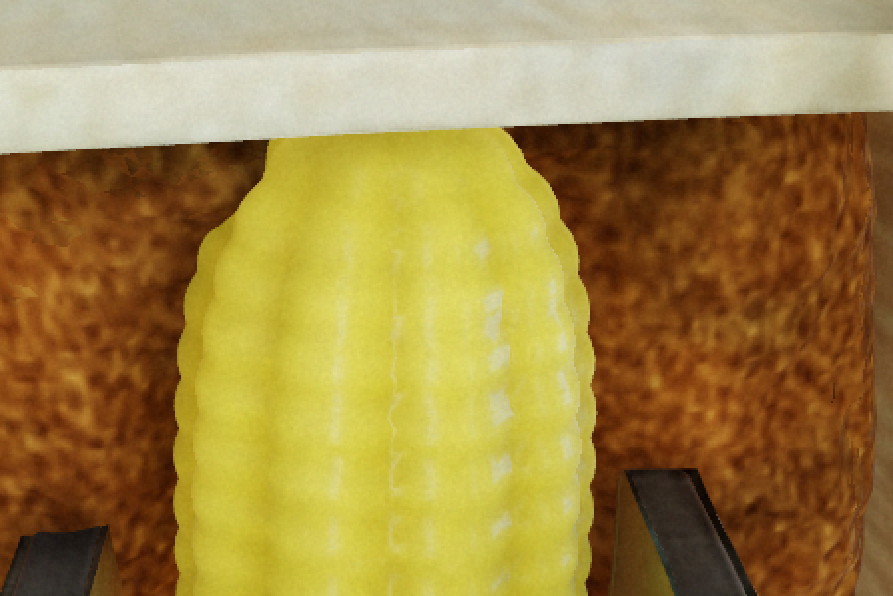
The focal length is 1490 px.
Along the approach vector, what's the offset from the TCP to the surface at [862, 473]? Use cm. 0.8cm
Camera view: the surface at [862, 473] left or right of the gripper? right
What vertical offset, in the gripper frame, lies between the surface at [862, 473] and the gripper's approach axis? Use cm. up by 0.2cm
